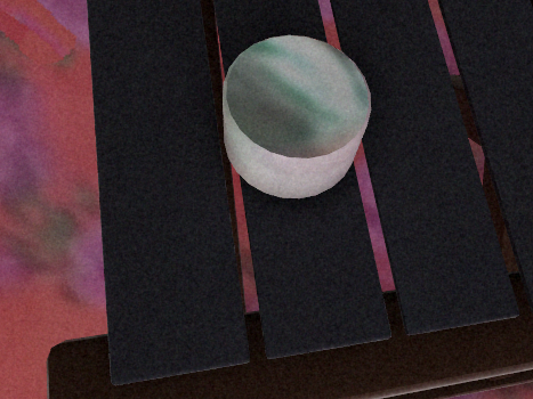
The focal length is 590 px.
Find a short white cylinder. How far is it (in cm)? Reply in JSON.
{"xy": [279, 102], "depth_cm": 15.9}
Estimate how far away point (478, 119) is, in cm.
20.0
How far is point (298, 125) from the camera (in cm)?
15.8
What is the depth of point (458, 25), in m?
0.213
